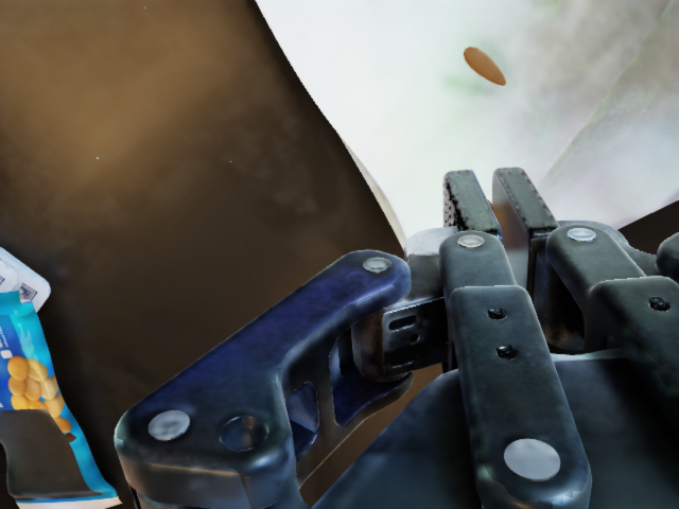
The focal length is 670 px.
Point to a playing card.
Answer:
[39,287]

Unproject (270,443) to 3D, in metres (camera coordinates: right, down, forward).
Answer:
(-0.009, 0.023, 0.083)

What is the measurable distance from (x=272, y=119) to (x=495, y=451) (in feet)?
0.630

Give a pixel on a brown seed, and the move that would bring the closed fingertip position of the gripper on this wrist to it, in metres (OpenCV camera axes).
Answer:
[475, 55], offset (0.008, -0.052, 0.049)

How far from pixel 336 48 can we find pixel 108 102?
0.281 feet

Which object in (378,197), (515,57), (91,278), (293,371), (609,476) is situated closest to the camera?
(609,476)

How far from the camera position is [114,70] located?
239 mm

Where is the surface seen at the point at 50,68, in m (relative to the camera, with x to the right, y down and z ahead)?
(-0.103, -0.066, 0.240)

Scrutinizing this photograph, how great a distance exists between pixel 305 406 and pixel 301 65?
5.99 inches

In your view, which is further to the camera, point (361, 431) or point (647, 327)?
point (361, 431)

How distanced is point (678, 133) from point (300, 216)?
0.142 meters

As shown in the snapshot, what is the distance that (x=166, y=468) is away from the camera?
82 mm

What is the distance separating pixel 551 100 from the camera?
0.219m

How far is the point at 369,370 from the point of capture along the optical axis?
4.89 inches

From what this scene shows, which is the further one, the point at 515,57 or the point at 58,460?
the point at 58,460

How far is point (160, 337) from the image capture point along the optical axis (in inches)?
11.51

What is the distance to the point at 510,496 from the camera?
68mm

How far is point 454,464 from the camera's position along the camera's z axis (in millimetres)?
80

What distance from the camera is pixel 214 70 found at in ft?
0.783
